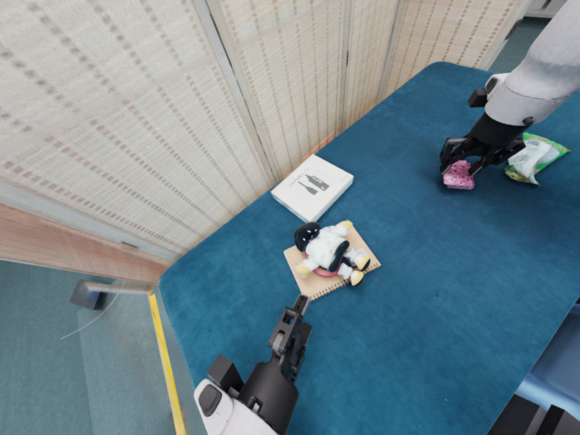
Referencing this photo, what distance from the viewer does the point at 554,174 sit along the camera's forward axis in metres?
0.468

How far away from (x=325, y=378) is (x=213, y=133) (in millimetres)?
631

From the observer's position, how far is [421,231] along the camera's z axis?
46.9cm

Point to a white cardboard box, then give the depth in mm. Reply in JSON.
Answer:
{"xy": [315, 173], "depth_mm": 575}

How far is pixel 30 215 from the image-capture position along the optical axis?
12.85 inches

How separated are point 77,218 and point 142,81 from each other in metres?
0.293

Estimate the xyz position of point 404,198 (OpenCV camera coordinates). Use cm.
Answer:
(33.5, -5.6, 51.9)

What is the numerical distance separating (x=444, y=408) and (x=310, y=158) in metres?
0.657

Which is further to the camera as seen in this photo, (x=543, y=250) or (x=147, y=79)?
(x=543, y=250)

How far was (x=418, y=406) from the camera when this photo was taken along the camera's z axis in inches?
13.00

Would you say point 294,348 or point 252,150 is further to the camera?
point 252,150

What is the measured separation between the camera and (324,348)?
1.302 ft

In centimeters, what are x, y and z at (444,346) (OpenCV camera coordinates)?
(31.5, 26.2, 36.0)

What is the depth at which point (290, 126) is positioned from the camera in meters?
0.658

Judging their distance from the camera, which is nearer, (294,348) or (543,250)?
(294,348)

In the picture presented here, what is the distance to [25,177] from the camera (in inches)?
11.03

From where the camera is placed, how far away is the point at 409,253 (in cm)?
45.0

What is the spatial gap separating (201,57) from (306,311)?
0.610 metres
